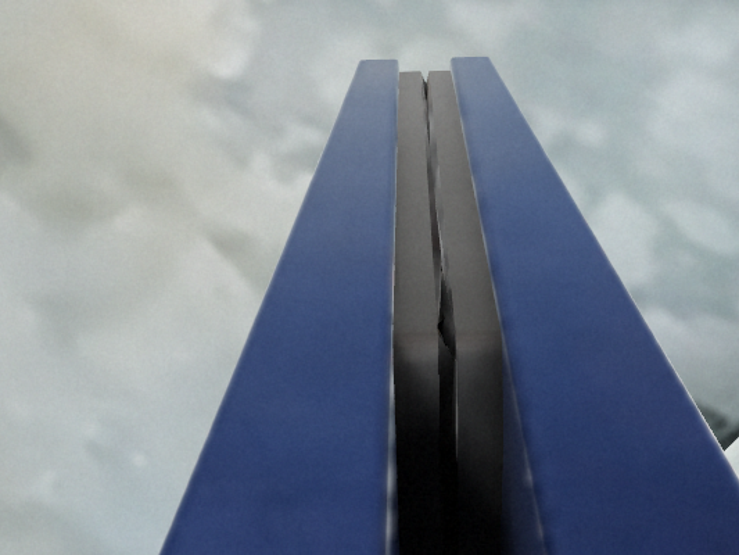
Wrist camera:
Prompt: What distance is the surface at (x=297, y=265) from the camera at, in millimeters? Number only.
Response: 45

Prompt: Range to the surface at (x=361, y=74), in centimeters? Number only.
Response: 8.0

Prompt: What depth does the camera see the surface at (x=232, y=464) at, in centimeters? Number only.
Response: 3.1

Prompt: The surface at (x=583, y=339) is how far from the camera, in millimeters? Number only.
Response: 37

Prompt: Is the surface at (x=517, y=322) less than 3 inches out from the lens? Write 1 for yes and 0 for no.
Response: 1

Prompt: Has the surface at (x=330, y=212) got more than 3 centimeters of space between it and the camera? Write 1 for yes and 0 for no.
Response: 1

